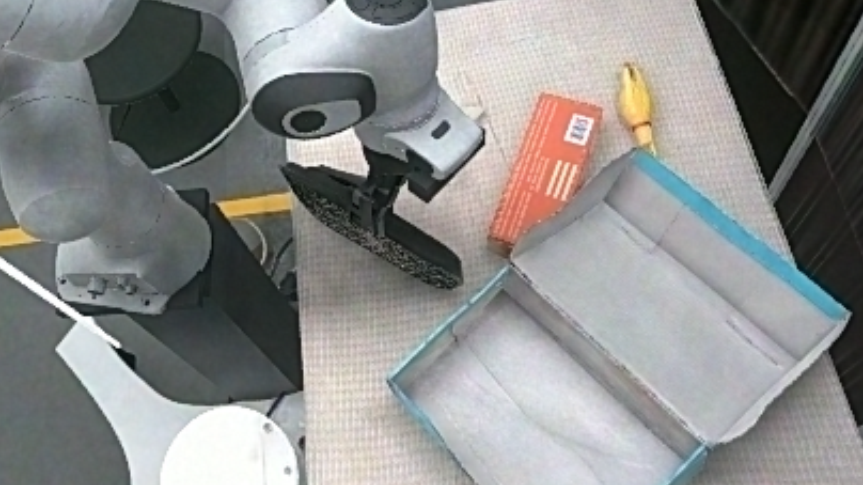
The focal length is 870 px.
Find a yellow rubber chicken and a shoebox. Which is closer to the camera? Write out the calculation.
Yellow rubber chicken: pixel (633, 103), depth ≈ 114.3 cm
Shoebox: pixel (716, 306), depth ≈ 101.1 cm
Comparison: 101.1 < 114.3
Answer: shoebox
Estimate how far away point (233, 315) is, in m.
1.267
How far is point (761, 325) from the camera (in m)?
0.996
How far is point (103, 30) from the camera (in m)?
0.640
